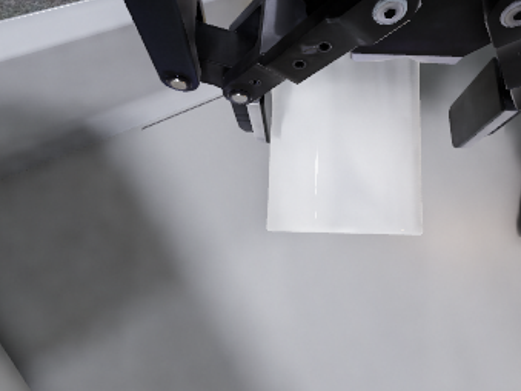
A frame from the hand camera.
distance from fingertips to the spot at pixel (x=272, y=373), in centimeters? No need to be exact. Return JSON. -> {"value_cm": 15}
